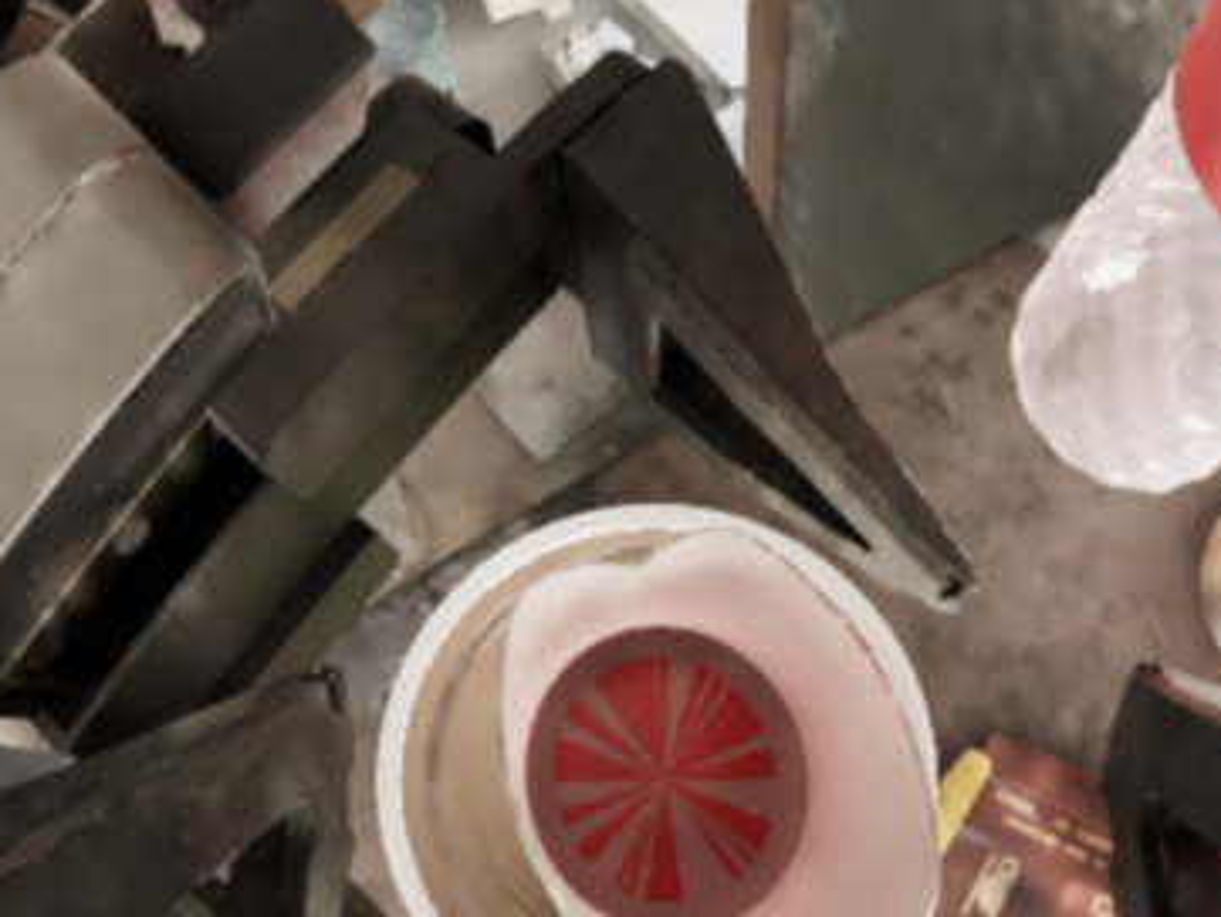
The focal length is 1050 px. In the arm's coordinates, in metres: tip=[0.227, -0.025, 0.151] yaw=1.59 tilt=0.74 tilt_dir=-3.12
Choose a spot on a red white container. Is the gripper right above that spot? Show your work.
Red white container: at (786, 813)
Going straight down, the gripper lands at: (730, 756)
Error right in the picture ≈ 0.010 m
Error up in the picture ≈ -0.010 m
Picture right, in the arm's axes = (cos(yaw), sin(yaw)) = (cos(1.59), sin(1.59)) = (-0.019, 1.000)
Picture up, in the arm's axes = (-sin(yaw), cos(yaw)) = (-1.000, -0.019)
Move = error right * picture right + error up * picture up = 0.010 * (-0.019, 1.000) + (-0.010) * (-1.000, -0.019) = (0.010, 0.010) m
New position = tip + move = (0.227, -0.025) + (0.010, 0.010) = (0.237, -0.015) m
Length of the move = sqrt(0.010^2 + 0.010^2) = 0.014 m
Lined up (within 0.02 m)? 0.014 < 0.02, so yes
